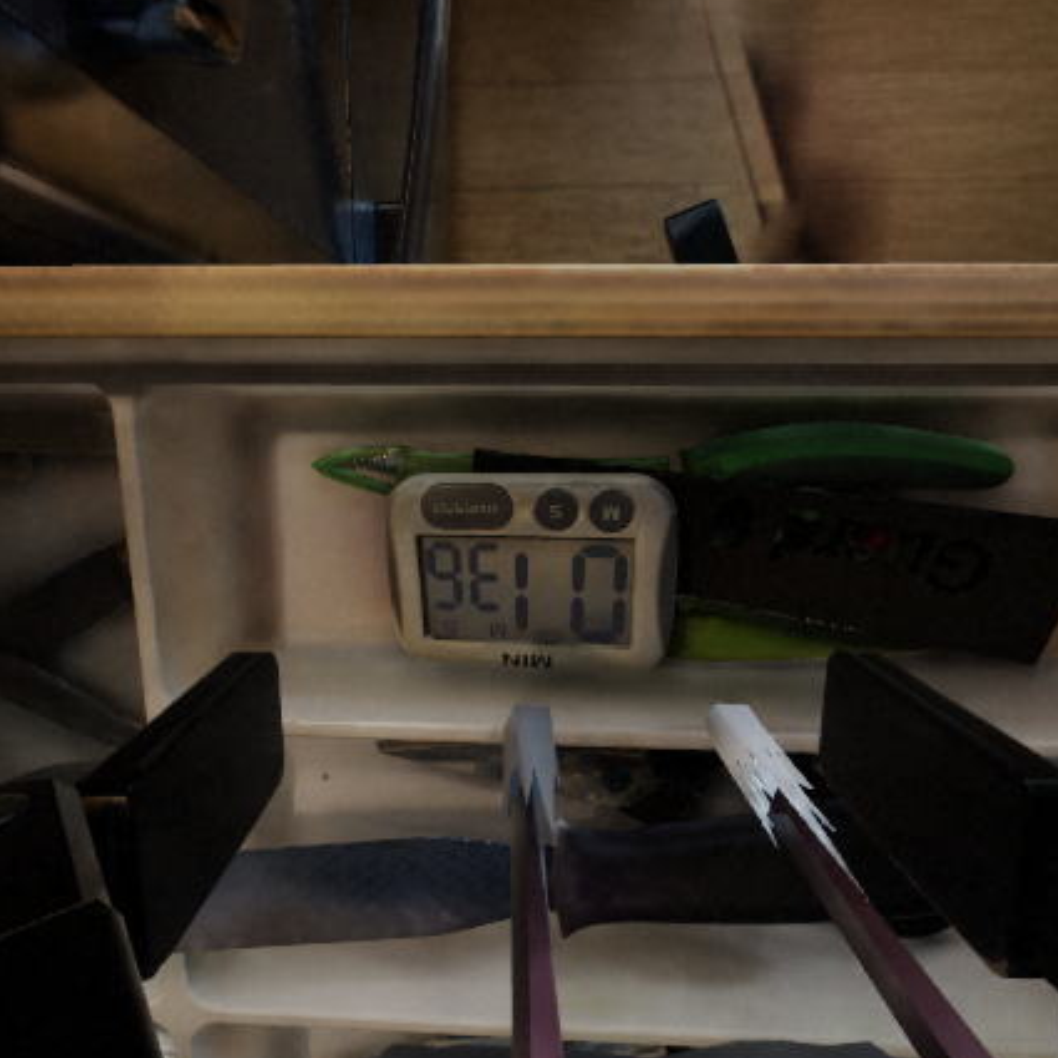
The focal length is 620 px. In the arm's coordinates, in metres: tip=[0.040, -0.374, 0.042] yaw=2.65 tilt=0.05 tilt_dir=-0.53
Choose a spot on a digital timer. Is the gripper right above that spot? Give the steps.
Digital timer: pixel (578, 571)
Going straight down, the gripper lands at: (545, 575)
Offset right in the picture ≈ 0.009 m
Offset up in the picture ≈ 0.002 m
Picture right, in the arm's axes = (cos(yaw), sin(yaw)) = (cos(2.65), sin(2.65)) = (-0.882, 0.472)
Picture up, in the arm's axes = (-sin(yaw), cos(yaw)) = (-0.472, -0.882)
Move = offset right × picture right + offset up × picture up = 0.009 × (-0.882, 0.472) + 0.002 × (-0.472, -0.882) = (-0.009, 0.002) m
New position = tip + move = (0.040, -0.374) + (-0.009, 0.002) = (0.031, -0.372) m
Distance to move = √((-0.009)² + 0.002²) = 0.009 m
Lined up (within 0.02 m)? 0.009 < 0.02, so yes
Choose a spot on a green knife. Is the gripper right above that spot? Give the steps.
Green knife: pixel (777, 451)
Going straight down, the gripper lands at: (545, 575)
Offset right in the picture ≈ 0.067 m
Offset up in the picture ≈ 0.036 m
Picture right, in the arm's axes = (cos(yaw), sin(yaw)) = (cos(2.65), sin(2.65)) = (-0.882, 0.472)
Picture up, in the arm's axes = (-sin(yaw), cos(yaw)) = (-0.472, -0.882)
Move = offset right × picture right + offset up × picture up = 0.067 × (-0.882, 0.472) + 0.036 × (-0.472, -0.882) = (-0.076, 0.000) m
New position = tip + move = (0.040, -0.374) + (-0.076, 0.000) = (-0.036, -0.374) m
Distance to move = √((-0.076)² + 0.000²) = 0.076 m
Lined up (within 0.02 m)? 0.076 ≥ 0.02, so no
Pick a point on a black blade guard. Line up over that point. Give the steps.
Black blade guard: pixel (852, 583)
Going straight down, the gripper lands at: (545, 575)
Offset right in the picture ≈ 0.090 m
Offset up in the picture ≈ -0.003 m
Picture right, in the arm's axes = (cos(yaw), sin(yaw)) = (cos(2.65), sin(2.65)) = (-0.882, 0.472)
Picture up, in the arm's axes = (-sin(yaw), cos(yaw)) = (-0.472, -0.882)
Move = offset right × picture right + offset up × picture up = 0.090 × (-0.882, 0.472) + (-0.003) × (-0.472, -0.882) = (-0.078, 0.045) m
New position = tip + move = (0.040, -0.374) + (-0.078, 0.045) = (-0.038, -0.329) m
Distance to move = √((-0.078)² + 0.045²) = 0.090 m
Lined up before the move (within 0.02 m)? 0.090 ≥ 0.02, so no
